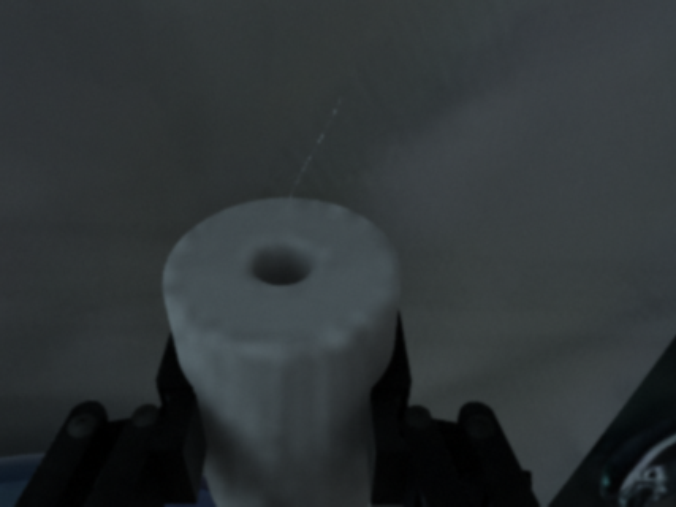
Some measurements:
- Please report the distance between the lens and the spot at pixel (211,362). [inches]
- roughly 3.6 inches
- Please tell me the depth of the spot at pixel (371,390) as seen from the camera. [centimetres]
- roughly 10.3 centimetres
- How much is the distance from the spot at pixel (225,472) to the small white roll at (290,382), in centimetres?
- roughly 3.4 centimetres
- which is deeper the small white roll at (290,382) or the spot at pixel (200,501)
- the spot at pixel (200,501)
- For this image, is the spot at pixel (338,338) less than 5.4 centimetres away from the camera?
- nope
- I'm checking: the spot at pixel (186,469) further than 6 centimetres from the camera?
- yep
